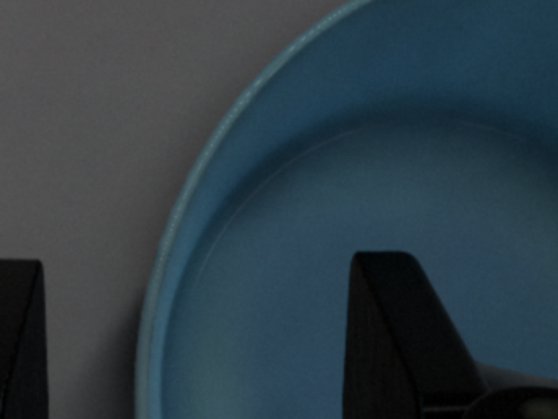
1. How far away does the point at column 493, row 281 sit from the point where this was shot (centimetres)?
21.4 cm
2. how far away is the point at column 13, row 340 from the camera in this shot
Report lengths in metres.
0.109 m
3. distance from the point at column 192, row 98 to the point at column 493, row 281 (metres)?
0.060 m
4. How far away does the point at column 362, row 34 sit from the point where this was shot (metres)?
0.173 m
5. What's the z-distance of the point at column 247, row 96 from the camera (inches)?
6.1 in
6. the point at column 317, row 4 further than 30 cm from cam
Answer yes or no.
no
